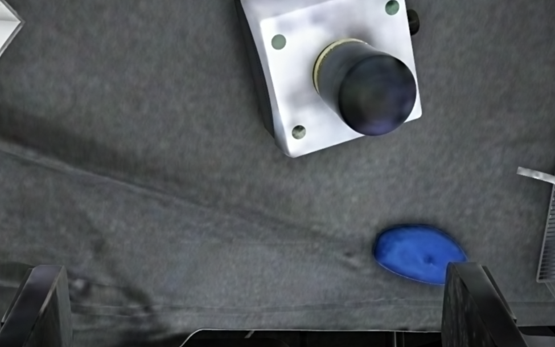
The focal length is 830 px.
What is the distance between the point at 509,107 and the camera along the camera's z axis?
509 mm

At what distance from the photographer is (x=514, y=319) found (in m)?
0.166

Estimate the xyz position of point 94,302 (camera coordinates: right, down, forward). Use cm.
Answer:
(-10.5, 7.4, 46.9)

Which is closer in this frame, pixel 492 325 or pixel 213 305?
pixel 492 325

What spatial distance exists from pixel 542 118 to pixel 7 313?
1.380 feet

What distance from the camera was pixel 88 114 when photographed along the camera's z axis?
1.448 ft

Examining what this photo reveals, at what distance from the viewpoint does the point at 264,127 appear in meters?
0.472

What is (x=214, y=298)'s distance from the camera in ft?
1.643

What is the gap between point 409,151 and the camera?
50.2cm

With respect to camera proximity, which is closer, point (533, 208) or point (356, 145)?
point (356, 145)

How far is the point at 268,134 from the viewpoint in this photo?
0.474 meters

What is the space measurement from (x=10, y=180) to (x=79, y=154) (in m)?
0.042

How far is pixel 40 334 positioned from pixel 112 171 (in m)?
0.286

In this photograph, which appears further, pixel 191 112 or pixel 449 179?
pixel 449 179

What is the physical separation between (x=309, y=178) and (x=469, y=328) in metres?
0.324

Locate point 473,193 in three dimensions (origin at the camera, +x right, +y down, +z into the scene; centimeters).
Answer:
(12.3, 1.3, 52.4)

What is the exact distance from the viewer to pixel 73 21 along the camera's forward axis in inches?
16.55

